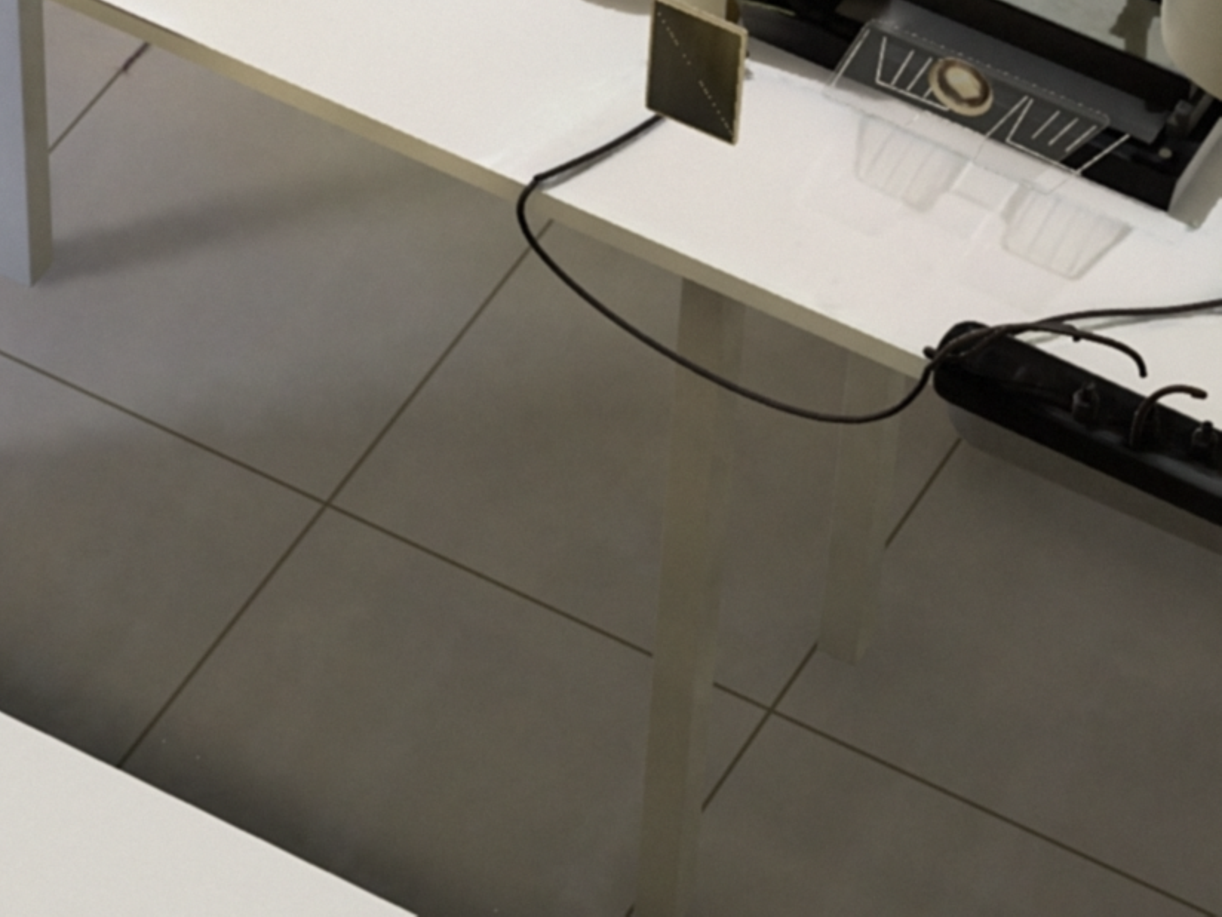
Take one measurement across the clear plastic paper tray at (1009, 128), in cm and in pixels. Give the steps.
Real size ≈ 18.9 cm
Opposite edges: (845, 56), (1070, 152)
Size in pixels = sqrt((1070 - 845)^2 + (152 - 56)^2) = 245 px
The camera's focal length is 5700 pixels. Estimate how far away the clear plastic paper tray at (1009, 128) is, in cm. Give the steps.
Distance from the camera = focal length * real size / size in pixels = 5700 * 18.9 / 245 = 439.7 cm
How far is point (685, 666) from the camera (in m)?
4.649
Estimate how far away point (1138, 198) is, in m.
4.292
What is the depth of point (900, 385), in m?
4.874
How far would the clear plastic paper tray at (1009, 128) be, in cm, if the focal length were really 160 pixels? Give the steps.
Distance from the camera = focal length * real size / size in pixels = 160 * 18.9 / 245 = 12.3 cm
